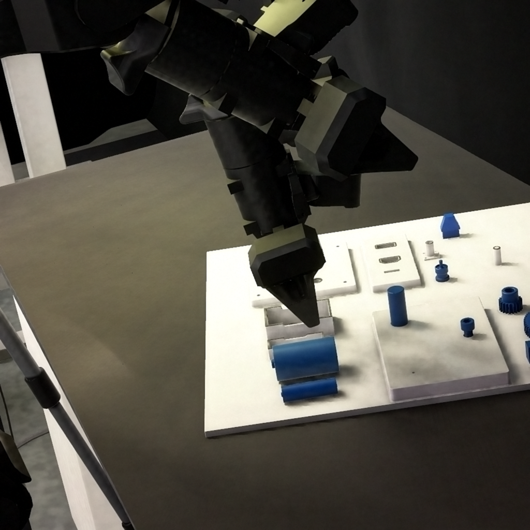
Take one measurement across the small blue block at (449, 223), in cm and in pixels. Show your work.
Actual span ≈ 2.7 cm
Edge pixels: (448, 213), (451, 238)
Span in pixels = √((451 − 448)² + (238 − 213)²) = 25 px
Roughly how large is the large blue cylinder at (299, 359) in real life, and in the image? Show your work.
Actual span ≈ 6.1 cm
Edge pixels: (271, 364), (336, 353)
Span in pixels = √((336 − 271)² + (364 − 353)²) = 66 px
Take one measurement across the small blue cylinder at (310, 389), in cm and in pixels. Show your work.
Actual span ≈ 5.0 cm
Edge pixels: (281, 394), (336, 385)
Span in pixels = √((336 − 281)² + (394 − 385)²) = 56 px
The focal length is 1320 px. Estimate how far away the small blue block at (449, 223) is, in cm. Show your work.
Distance from the camera = focal length × actual span ÷ span in pixels = 1320 × 2.7 ÷ 25 = 142.6 cm
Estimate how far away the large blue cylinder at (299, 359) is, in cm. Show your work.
Distance from the camera = focal length × actual span ÷ span in pixels = 1320 × 6.1 ÷ 66 = 122.0 cm
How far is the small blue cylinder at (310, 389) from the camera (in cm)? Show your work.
Distance from the camera = focal length × actual span ÷ span in pixels = 1320 × 5.0 ÷ 56 = 117.9 cm
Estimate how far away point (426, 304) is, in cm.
128.6
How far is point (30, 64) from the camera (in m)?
2.840
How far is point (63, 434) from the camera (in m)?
2.107
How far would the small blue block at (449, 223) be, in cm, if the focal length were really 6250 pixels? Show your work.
Distance from the camera = focal length × actual span ÷ span in pixels = 6250 × 2.7 ÷ 25 = 675.0 cm
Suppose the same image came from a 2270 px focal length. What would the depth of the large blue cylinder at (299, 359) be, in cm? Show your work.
Distance from the camera = focal length × actual span ÷ span in pixels = 2270 × 6.1 ÷ 66 = 209.8 cm
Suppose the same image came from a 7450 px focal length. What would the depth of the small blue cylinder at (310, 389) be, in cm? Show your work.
Distance from the camera = focal length × actual span ÷ span in pixels = 7450 × 5.0 ÷ 56 = 665.2 cm
